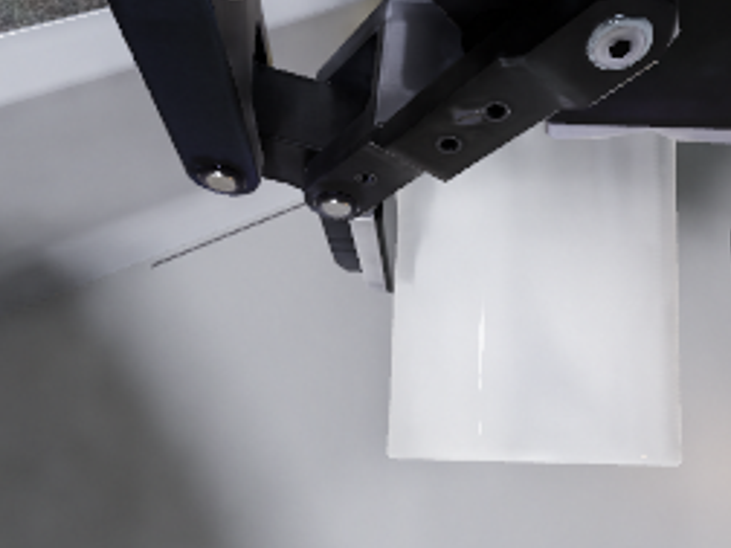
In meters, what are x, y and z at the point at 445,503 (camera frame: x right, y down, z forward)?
(0.027, 0.078, 0.196)

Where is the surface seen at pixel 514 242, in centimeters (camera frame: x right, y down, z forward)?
(3.5, -0.7, 14.4)

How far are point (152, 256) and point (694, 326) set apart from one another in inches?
8.12

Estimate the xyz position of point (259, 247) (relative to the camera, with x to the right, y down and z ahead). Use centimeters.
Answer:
(-3.2, -0.7, 20.6)

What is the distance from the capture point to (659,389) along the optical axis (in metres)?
0.138

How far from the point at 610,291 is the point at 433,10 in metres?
0.072

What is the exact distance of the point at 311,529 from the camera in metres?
0.184

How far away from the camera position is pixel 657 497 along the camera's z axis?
21.6 centimetres

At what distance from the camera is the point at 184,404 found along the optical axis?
0.187 meters

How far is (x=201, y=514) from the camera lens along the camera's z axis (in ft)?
0.586

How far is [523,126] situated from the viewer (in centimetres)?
8.2

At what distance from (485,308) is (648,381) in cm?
4.2

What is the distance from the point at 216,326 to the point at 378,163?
0.365 ft

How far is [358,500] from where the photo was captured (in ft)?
0.623

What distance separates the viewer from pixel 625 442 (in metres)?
0.128

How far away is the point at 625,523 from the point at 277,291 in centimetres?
15.3

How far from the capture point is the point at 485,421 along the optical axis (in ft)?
0.439
